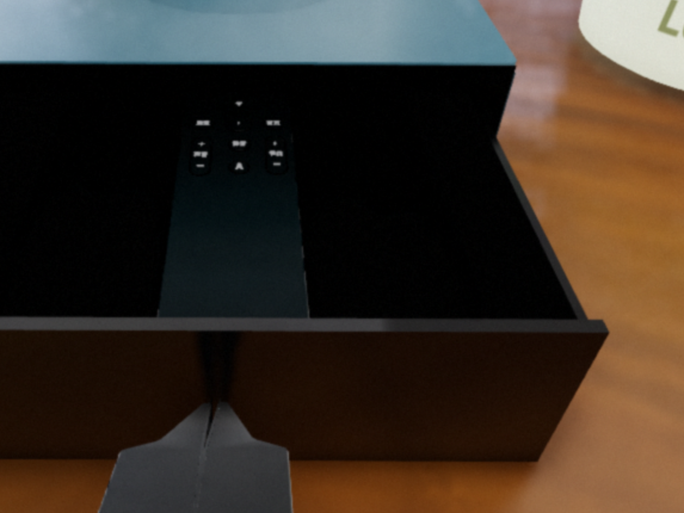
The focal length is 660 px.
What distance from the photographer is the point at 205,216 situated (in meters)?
0.18

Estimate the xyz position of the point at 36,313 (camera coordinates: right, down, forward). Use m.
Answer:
(-0.083, 0.016, 0.172)

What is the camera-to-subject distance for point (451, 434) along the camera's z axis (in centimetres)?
15.2

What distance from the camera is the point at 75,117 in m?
0.24

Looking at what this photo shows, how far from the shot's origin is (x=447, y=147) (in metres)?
0.21

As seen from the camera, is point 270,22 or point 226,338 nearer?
point 226,338

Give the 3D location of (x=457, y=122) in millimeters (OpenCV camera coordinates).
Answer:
(34, -41, 204)

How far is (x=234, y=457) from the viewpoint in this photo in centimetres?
10.0

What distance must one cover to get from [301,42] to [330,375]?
9.3 cm

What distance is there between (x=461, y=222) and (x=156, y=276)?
9.1 cm

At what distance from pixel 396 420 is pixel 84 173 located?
13.5cm

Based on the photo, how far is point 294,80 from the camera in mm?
172

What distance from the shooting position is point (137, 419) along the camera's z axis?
0.14 meters

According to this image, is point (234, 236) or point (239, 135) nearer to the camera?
point (234, 236)

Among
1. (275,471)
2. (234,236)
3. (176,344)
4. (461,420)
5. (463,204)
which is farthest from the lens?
(463,204)

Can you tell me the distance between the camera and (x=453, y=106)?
20.8cm

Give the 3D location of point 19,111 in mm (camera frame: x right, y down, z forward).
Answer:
(-99, -44, 189)

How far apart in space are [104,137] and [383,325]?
151 millimetres

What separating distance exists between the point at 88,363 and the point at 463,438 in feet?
0.27

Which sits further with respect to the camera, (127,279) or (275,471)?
(127,279)

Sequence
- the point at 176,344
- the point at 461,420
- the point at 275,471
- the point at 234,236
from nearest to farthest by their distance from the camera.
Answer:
the point at 275,471
the point at 176,344
the point at 461,420
the point at 234,236

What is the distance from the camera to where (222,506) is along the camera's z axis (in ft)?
0.29

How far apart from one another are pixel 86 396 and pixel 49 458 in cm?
2.7
